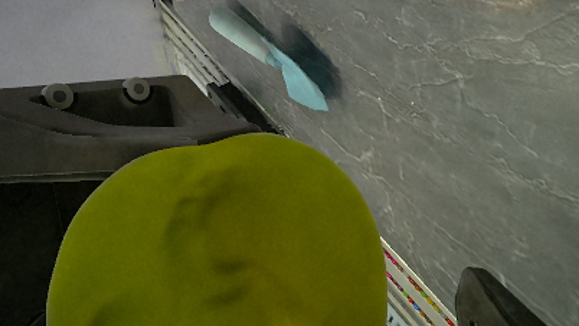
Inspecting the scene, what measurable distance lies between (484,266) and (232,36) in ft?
1.018

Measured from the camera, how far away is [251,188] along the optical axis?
0.218ft

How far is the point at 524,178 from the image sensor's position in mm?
241

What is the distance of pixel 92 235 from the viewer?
0.070 meters

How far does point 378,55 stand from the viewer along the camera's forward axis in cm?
30.0

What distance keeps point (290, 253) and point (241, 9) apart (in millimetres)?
432

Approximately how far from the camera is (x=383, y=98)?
1.038 feet

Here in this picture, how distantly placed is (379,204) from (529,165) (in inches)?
6.61

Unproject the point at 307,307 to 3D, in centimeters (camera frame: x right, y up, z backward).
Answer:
(0.3, -2.0, -6.2)

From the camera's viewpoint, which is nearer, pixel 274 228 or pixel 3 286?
pixel 274 228

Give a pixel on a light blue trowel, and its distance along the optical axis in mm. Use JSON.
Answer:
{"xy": [293, 77], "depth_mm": 397}

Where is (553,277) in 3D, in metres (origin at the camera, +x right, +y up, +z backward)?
(0.155, -0.067, -0.256)

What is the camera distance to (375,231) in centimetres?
7.8

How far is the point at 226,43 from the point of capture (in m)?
0.535

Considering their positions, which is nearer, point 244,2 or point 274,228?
point 274,228

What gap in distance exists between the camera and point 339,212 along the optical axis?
71 millimetres

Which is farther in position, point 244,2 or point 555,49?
point 244,2

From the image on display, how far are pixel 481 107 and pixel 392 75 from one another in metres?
0.071
